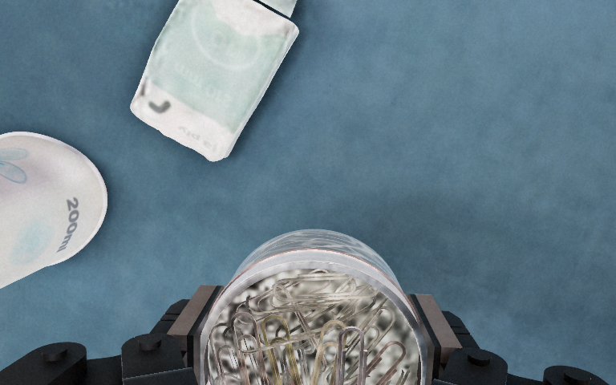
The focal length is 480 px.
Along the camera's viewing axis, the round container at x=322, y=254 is 124 mm out.
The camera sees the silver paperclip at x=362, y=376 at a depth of 129 mm.
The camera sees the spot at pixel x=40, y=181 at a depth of 212 mm.
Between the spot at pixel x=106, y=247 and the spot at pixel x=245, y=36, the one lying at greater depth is the spot at pixel x=106, y=247.
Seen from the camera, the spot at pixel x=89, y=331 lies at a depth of 268 mm.
